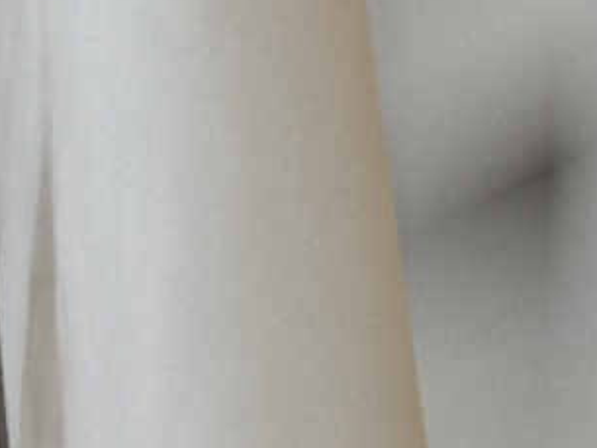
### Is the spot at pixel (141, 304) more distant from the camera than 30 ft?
No

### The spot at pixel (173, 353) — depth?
12.0 ft

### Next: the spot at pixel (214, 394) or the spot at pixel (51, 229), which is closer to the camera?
The spot at pixel (214, 394)

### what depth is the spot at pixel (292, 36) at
9.7 ft

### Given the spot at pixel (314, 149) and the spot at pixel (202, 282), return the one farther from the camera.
The spot at pixel (202, 282)

